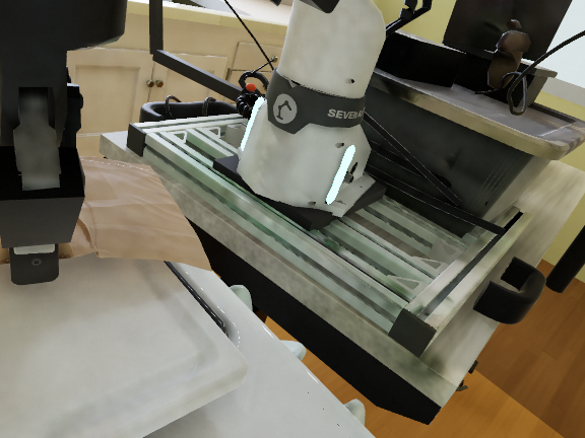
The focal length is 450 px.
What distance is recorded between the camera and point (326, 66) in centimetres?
49.4

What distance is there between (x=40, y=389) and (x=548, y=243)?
2.794 ft

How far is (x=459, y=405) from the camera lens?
1652mm

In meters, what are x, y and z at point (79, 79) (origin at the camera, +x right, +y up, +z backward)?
(-0.762, 0.500, -1.567)

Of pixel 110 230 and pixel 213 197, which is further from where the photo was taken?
pixel 213 197

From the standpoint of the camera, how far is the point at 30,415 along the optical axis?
183 millimetres

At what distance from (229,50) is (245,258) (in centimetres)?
164.2

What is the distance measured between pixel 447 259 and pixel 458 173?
0.127 meters

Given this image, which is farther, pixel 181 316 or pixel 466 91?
pixel 466 91

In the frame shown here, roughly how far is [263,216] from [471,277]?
265 mm

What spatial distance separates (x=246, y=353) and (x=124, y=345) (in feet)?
0.316

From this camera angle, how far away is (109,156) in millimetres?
690

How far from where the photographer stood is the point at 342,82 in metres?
0.504

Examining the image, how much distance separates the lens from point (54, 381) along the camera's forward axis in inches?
7.83

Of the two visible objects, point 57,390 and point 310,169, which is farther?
point 310,169

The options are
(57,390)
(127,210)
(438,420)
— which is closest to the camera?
(57,390)

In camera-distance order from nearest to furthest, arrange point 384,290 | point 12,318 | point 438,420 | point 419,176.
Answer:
1. point 12,318
2. point 384,290
3. point 419,176
4. point 438,420

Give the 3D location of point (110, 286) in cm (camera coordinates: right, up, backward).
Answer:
(-10.7, -4.0, -25.9)

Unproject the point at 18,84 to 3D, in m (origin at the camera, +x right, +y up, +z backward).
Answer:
(-0.090, 0.044, -0.142)

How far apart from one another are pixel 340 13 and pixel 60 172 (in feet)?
1.310

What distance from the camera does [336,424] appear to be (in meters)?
0.277

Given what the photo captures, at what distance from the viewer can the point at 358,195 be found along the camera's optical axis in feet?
2.069

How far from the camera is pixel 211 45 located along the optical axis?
190.7 centimetres
